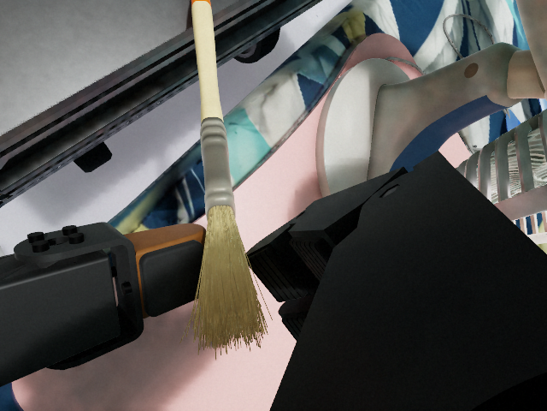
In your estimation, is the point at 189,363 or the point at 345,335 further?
the point at 189,363

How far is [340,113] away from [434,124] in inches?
4.10

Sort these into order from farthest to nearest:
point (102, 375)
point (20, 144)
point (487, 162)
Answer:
point (102, 375)
point (20, 144)
point (487, 162)

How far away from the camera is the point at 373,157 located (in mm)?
370

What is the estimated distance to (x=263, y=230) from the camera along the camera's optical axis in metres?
0.347

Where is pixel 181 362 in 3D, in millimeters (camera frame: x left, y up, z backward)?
(92, -156, -308)

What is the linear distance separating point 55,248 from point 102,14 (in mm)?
164

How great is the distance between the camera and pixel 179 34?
0.200 meters

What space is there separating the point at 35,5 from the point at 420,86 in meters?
0.323

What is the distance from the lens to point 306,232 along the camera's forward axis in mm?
74

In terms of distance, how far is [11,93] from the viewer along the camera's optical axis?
164 millimetres

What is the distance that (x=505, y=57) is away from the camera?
249 mm

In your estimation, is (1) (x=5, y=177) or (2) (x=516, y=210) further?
(1) (x=5, y=177)

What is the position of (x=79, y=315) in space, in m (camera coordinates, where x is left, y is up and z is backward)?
(0.054, -0.031, -0.087)

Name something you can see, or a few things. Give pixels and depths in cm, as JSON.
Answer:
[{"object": "paint brush", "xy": [219, 305], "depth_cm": 8.8}]

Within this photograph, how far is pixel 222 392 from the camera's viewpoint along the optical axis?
1.063ft

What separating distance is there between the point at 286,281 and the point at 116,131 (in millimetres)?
267

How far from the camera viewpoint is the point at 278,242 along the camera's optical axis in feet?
0.343
